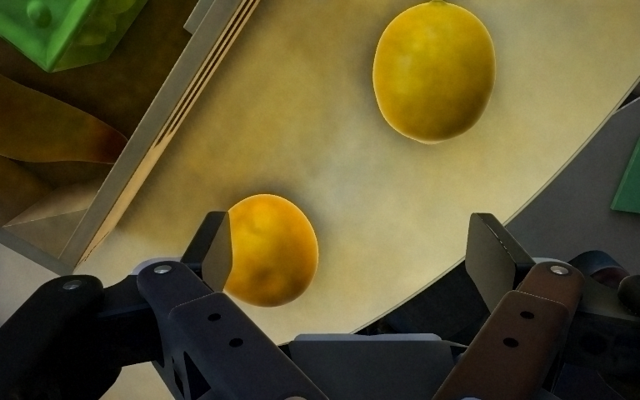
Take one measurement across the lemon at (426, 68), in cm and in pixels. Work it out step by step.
True size ≈ 5.2 cm
Edges: (376, 51), (492, 92)
Size in pixels = √((492 - 376)² + (92 - 51)²) = 123 px
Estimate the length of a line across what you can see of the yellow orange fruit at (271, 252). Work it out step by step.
True size ≈ 5.6 cm
Edges: (268, 307), (275, 196)
Size in pixels = √((275 - 268)² + (307 - 196)²) = 111 px
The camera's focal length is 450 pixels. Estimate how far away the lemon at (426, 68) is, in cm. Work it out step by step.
Depth = focal length · true size / size in pixels = 450 · 5.2 / 123 = 19.0 cm
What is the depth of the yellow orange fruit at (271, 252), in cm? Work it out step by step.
Depth = focal length · true size / size in pixels = 450 · 5.6 / 111 = 22.7 cm
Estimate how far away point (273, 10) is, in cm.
22.1
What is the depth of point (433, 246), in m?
0.27
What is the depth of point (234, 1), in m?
0.17
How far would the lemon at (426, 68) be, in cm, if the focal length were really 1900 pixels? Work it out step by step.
Depth = focal length · true size / size in pixels = 1900 · 5.2 / 123 = 80.3 cm
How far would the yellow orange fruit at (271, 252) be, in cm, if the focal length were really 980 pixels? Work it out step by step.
Depth = focal length · true size / size in pixels = 980 · 5.6 / 111 = 49.4 cm
